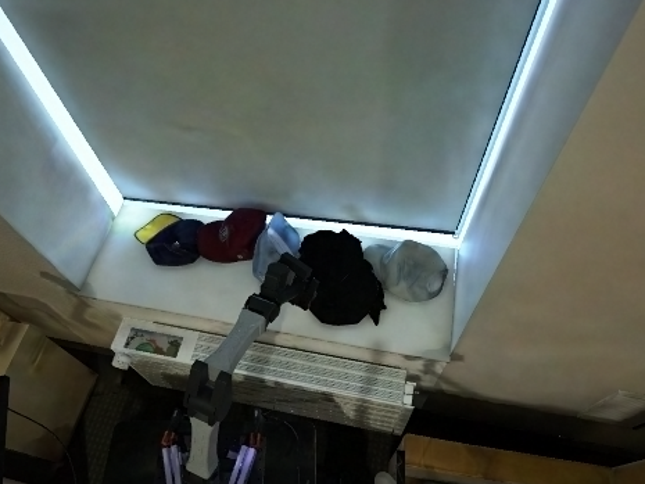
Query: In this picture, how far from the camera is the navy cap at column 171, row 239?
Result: 5.8 feet
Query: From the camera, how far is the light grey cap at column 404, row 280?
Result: 5.2 feet
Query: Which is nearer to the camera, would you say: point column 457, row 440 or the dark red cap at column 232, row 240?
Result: The dark red cap at column 232, row 240
